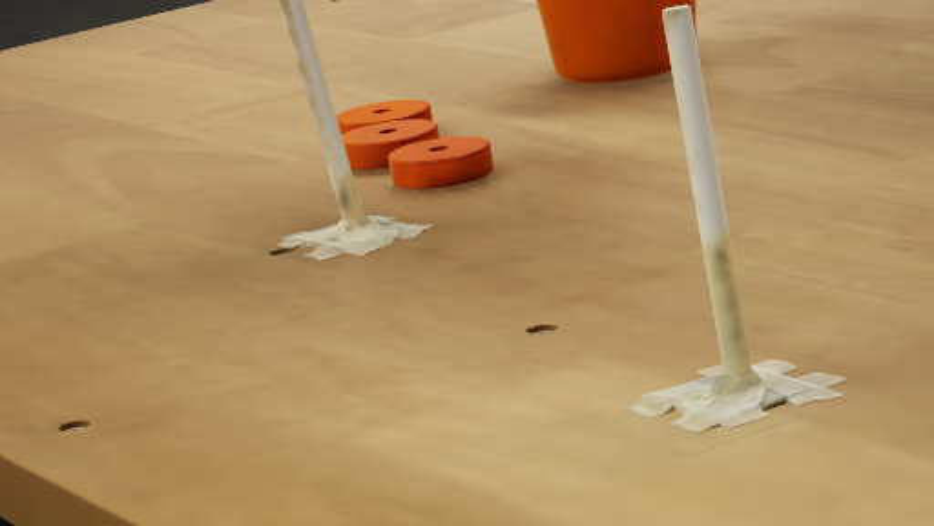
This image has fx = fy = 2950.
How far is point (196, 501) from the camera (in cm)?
73.3
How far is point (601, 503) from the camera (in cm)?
68.8
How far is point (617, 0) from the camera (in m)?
1.150
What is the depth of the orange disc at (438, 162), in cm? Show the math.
Physical span ≈ 3.6 cm
Endpoints: (390, 171), (492, 154)
Span in the image = √((492 − 390)² + (171 − 154)²) = 103 px
Depth = focal length × physical span ÷ span in the image = 2950 × 3.6 ÷ 103 = 103.1 cm
